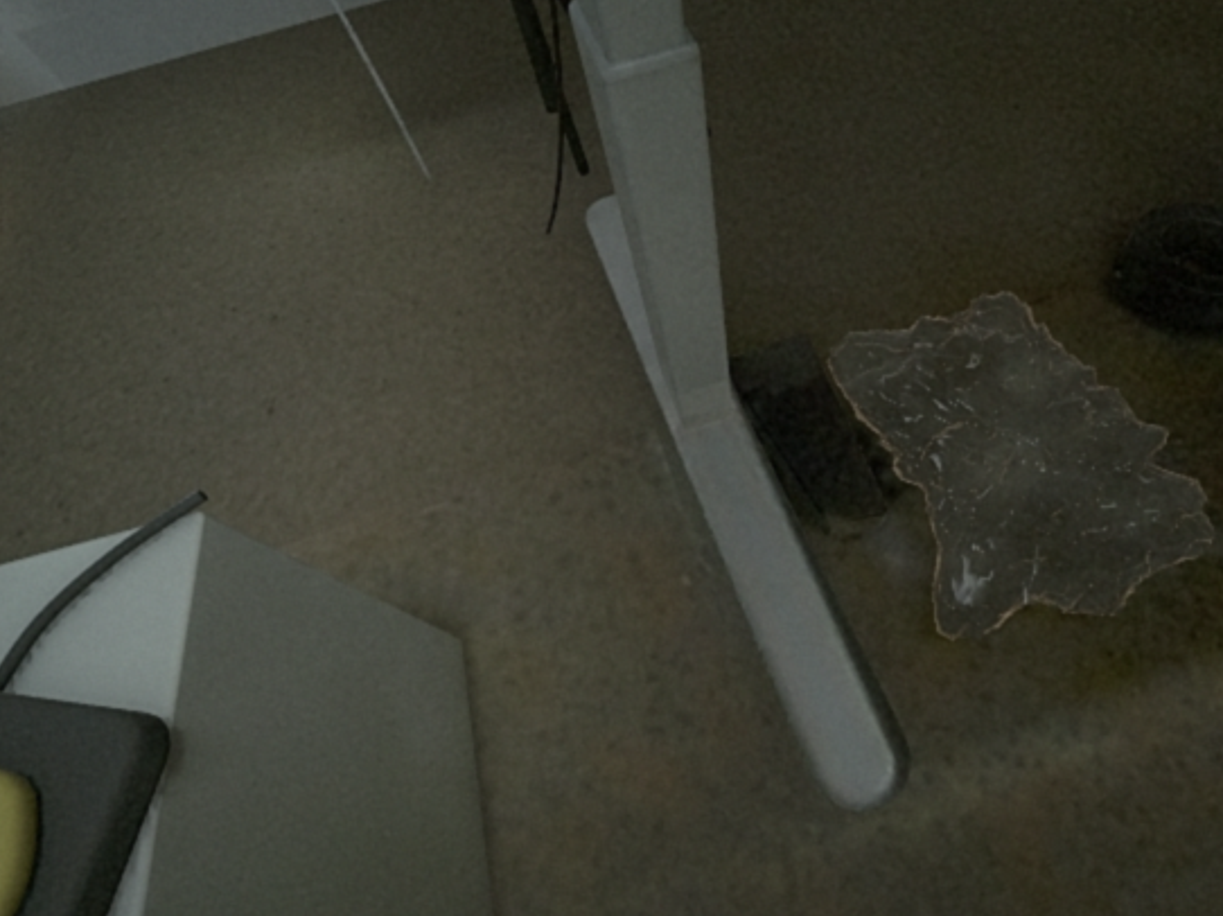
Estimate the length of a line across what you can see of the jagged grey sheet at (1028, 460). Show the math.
Real size: about 27.6 cm
Endpoints: (966, 309), (1092, 613)
Apparent size = sqrt((1092 - 966)^2 + (613 - 309)^2) = 329 px
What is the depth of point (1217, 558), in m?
0.52
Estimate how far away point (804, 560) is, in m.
0.52
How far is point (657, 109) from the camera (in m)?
0.32
